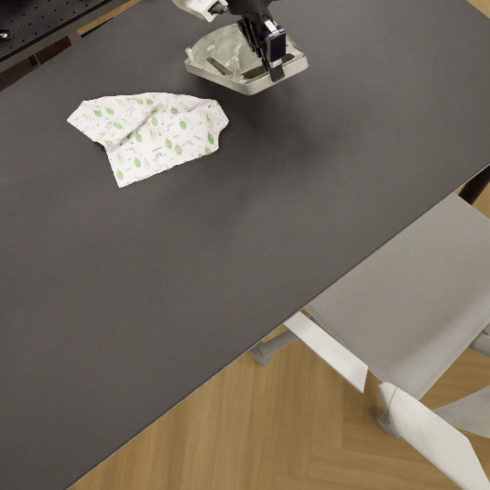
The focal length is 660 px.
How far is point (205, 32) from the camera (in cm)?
132.0
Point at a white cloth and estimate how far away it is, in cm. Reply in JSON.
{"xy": [193, 129], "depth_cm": 121.4}
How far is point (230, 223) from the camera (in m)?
1.141
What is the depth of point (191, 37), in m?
1.320
